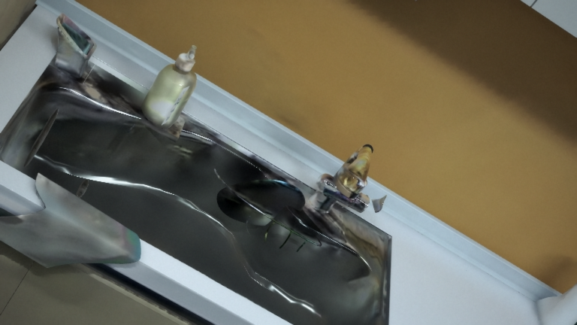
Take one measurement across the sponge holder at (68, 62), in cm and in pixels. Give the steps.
True span ≈ 9.5 cm
Opposite edges: (57, 66), (80, 28)
Span in pixels = sqrt((80 - 57)^2 + (66 - 28)^2) = 44 px
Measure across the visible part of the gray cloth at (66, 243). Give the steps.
True span ≈ 12.9 cm
Opposite edges: (52, 267), (90, 204)
Span in pixels = sqrt((90 - 52)^2 + (267 - 204)^2) = 74 px
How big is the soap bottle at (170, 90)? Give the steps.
True span ≈ 19.5 cm
Opposite edges: (152, 123), (196, 46)
Span in pixels = sqrt((196 - 152)^2 + (123 - 46)^2) = 89 px
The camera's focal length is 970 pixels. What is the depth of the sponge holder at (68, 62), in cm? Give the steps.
Depth = focal length * true span / span in pixels = 970 * 9.5 / 44 = 209.4 cm
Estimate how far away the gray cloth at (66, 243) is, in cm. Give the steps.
Depth = focal length * true span / span in pixels = 970 * 12.9 / 74 = 169.1 cm
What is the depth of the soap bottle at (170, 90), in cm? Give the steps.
Depth = focal length * true span / span in pixels = 970 * 19.5 / 89 = 212.5 cm
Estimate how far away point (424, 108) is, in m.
2.181
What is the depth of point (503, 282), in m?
2.379
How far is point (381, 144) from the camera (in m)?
2.241
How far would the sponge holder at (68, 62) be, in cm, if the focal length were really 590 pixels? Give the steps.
Depth = focal length * true span / span in pixels = 590 * 9.5 / 44 = 127.4 cm
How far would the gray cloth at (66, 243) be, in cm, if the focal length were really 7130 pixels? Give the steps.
Depth = focal length * true span / span in pixels = 7130 * 12.9 / 74 = 1242.9 cm
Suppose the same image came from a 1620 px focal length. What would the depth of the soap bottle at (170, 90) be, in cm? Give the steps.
Depth = focal length * true span / span in pixels = 1620 * 19.5 / 89 = 354.9 cm
